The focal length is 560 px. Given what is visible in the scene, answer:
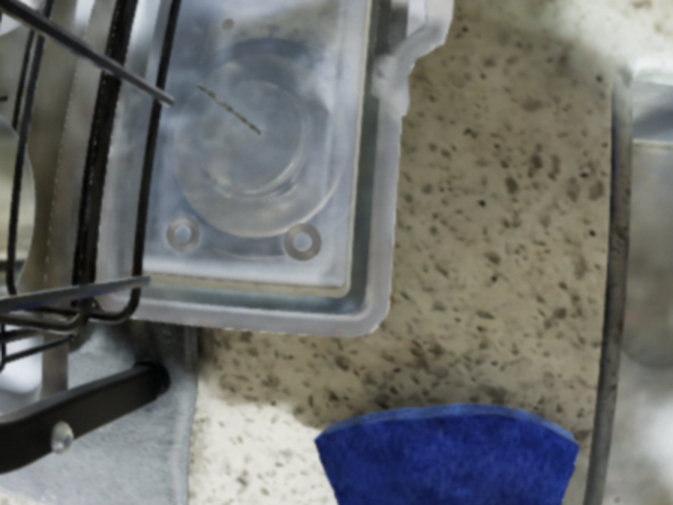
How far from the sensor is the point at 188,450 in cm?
21.4

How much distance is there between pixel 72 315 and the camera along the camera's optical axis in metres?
0.092

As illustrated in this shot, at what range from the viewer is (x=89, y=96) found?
0.178 m

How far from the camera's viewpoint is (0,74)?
196mm

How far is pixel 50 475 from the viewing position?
0.743 ft

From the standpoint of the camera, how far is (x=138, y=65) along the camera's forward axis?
5.47 inches

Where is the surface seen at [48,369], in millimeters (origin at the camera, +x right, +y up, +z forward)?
(-101, -41, 175)

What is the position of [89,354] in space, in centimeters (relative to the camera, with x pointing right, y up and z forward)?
(-10.5, -4.3, 21.8)

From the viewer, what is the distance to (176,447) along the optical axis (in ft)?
0.703

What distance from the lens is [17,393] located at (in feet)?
0.613

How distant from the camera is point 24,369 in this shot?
189 millimetres

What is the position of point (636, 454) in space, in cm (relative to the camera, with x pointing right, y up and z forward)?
(20.5, -14.8, 33.7)

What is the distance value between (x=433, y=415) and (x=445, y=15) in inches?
4.69

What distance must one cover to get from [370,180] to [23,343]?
0.489ft
